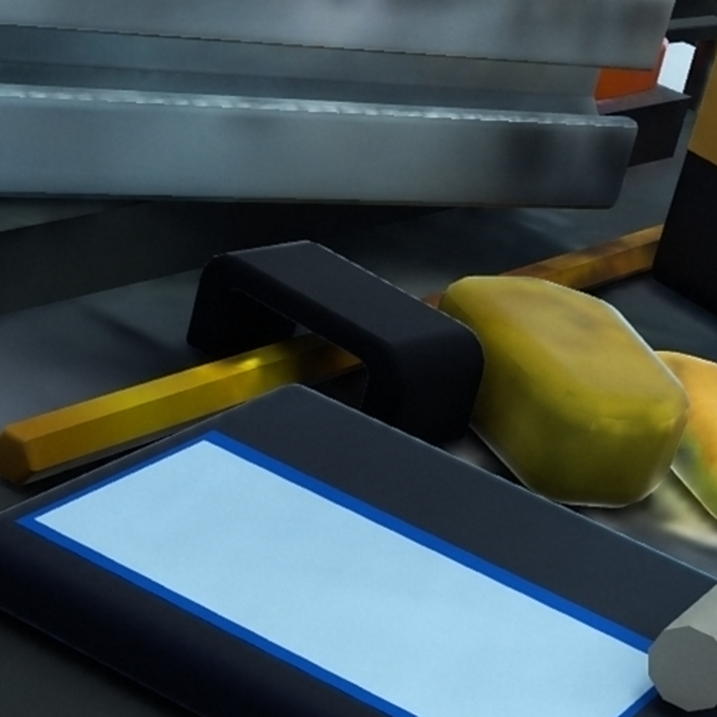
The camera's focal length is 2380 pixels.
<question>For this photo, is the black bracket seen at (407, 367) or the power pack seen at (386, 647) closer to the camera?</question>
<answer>The power pack.</answer>
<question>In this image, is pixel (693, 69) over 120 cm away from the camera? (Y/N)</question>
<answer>N.</answer>
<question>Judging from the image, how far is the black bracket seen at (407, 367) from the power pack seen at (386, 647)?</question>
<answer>6.6 cm.</answer>
